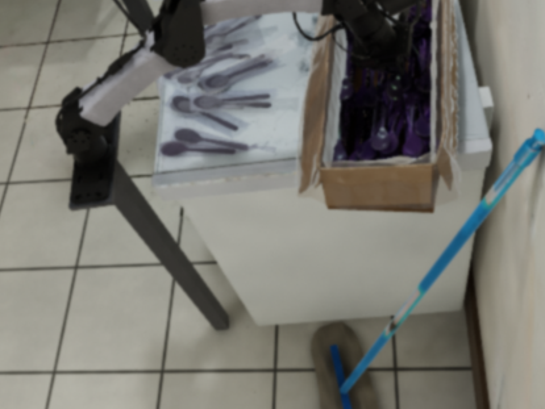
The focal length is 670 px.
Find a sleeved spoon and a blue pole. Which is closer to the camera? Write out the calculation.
Sleeved spoon: pixel (238, 40), depth ≈ 141.3 cm
Blue pole: pixel (514, 172), depth ≈ 98.4 cm
Comparison: 98.4 < 141.3
Answer: blue pole
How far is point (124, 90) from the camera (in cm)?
108.7
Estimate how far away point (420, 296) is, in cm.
133.4
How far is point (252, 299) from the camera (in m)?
1.811
